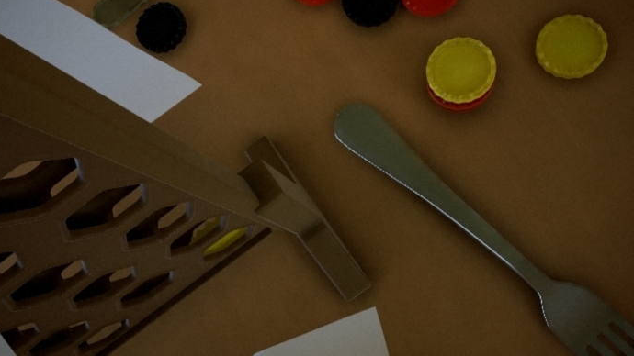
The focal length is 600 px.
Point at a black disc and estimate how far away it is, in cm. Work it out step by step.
Location: (170, 22)
Opposite edges: (142, 46), (180, 9)
Span in pixels = sqrt((180 - 142)**2 + (46 - 9)**2) = 53 px
Real span ~ 3.2 cm
Distance from the camera = focal length * real span / span in pixels = 600 * 3.2 / 53 = 36.2 cm
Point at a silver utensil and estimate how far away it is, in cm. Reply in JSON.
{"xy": [366, 130], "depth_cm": 31.8}
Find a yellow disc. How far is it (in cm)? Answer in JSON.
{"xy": [572, 39], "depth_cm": 29.8}
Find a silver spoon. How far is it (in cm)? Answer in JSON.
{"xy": [116, 6], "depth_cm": 38.4}
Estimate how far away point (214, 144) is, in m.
0.345
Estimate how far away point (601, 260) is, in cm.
27.6
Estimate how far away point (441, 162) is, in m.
0.306
